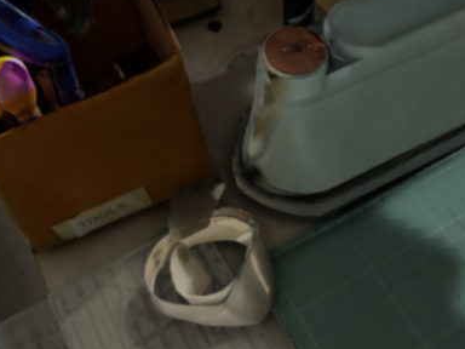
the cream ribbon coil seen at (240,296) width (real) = 6.5 cm
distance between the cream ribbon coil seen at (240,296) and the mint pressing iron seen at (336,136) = 10.1 cm
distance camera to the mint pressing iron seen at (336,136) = 36.1 cm
